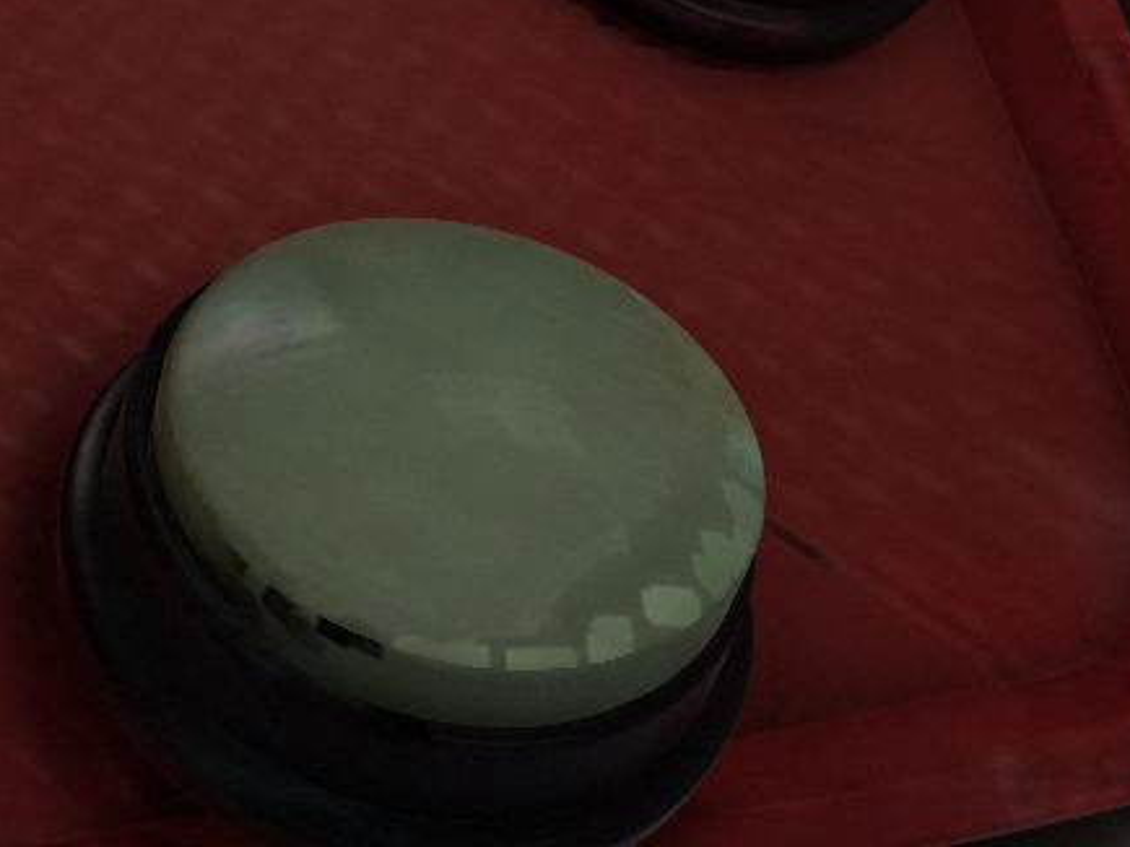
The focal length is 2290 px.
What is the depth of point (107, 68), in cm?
32.8
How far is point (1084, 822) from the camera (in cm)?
32.8
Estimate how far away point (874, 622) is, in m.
0.33
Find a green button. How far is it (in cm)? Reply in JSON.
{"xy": [292, 601], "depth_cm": 24.4}
